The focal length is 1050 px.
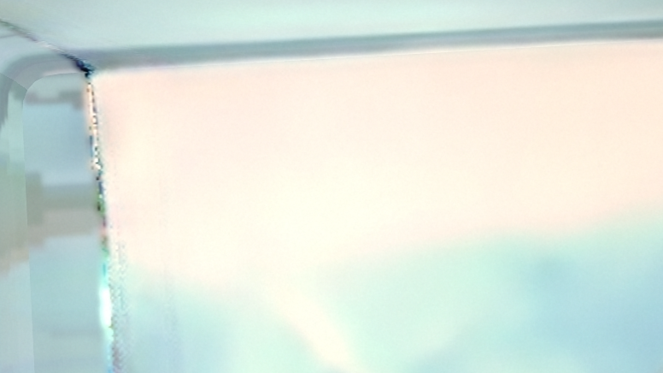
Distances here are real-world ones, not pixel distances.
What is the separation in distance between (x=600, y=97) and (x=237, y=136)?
0.166 metres

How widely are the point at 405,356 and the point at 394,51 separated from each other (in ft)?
0.455

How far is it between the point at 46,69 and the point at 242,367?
160mm

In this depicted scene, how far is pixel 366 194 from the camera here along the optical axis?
478 mm

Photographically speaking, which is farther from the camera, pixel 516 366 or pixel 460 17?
pixel 516 366

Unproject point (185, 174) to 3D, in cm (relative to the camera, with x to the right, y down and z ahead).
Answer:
(-6.6, -0.6, 47.3)

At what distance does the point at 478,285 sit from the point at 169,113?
0.161 meters

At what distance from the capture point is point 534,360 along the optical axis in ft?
1.594

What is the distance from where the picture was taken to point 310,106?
0.475 meters

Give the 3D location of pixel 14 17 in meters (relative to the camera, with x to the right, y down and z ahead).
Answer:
(-0.111, -0.059, 0.362)

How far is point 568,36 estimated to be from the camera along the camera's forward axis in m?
0.472

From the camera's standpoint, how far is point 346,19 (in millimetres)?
404

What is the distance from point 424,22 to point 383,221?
0.330 feet

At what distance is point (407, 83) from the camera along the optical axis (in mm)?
477

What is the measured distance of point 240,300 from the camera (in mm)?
476

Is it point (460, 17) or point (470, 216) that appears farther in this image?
point (470, 216)

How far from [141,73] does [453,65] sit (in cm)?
14.1

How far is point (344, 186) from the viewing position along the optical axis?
1.566 feet

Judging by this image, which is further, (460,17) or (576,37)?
(576,37)

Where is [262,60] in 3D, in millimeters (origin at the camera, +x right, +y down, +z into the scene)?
(-31, -57, 469)

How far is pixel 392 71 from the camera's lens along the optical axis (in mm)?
476
